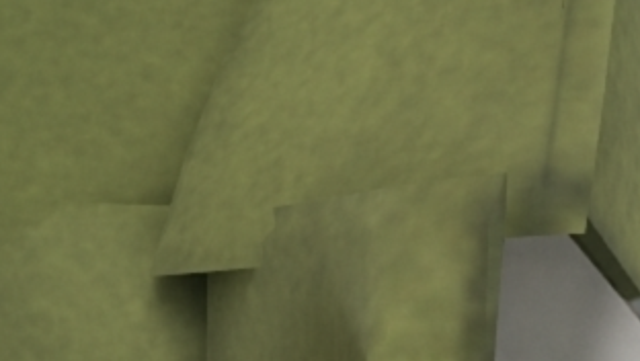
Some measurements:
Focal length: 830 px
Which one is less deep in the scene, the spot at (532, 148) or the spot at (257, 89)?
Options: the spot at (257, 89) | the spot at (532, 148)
the spot at (532, 148)
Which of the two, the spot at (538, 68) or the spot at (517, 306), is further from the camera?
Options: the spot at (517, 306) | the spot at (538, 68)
the spot at (517, 306)
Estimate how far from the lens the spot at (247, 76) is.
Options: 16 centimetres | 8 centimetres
16 centimetres
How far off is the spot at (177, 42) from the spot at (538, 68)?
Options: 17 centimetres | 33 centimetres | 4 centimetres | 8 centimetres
8 centimetres
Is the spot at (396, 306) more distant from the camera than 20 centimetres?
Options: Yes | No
No
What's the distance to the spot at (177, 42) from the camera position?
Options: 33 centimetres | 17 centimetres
17 centimetres
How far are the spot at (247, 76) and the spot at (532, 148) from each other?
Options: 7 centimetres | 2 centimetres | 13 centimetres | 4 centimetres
7 centimetres
